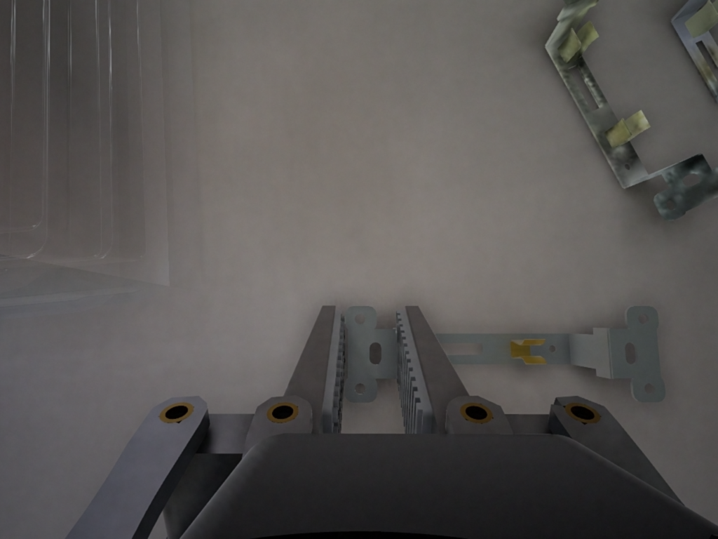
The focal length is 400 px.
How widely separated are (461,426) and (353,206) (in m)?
0.104

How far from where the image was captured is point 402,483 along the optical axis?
0.019 metres

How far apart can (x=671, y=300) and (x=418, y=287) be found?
0.098 metres

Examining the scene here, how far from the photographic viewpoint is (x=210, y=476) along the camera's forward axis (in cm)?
7.4

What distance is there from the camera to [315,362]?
0.102 meters

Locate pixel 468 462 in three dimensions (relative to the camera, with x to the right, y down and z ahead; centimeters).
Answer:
(0.6, 1.1, 2.2)

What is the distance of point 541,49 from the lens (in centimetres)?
16.9

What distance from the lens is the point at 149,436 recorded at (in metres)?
0.070

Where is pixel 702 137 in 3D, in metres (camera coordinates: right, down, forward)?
(0.141, -0.054, 0.165)

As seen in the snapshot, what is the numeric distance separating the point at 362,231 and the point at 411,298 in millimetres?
32

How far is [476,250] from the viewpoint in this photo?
158mm

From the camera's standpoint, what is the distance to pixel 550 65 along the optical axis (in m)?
0.169

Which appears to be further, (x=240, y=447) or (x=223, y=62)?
(x=223, y=62)

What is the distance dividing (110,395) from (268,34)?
0.157m

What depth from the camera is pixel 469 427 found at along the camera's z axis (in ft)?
0.238

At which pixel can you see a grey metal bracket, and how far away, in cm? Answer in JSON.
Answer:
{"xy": [580, 347], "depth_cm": 14.5}

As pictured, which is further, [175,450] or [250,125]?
[250,125]
